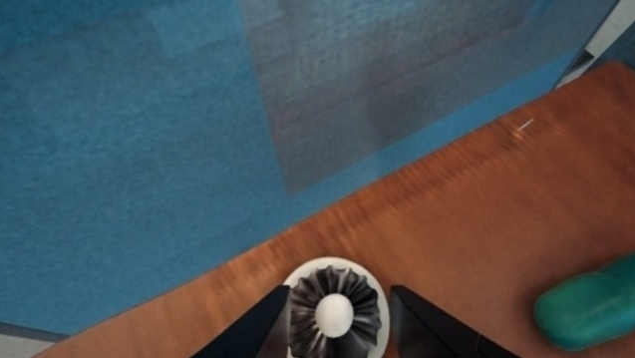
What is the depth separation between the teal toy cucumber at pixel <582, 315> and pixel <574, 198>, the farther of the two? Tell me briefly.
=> 47 millimeters farther.
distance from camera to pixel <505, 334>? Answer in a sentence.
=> It's 142 millimeters away.
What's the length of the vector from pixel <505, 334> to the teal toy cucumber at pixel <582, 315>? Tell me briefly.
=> About 30 millimeters apart.
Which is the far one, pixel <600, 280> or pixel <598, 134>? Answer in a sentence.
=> Pixel <598, 134> is further away.
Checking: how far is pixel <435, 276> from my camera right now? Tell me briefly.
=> Around 153 millimeters.
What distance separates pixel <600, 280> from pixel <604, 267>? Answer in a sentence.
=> That's roughly 15 millimeters.
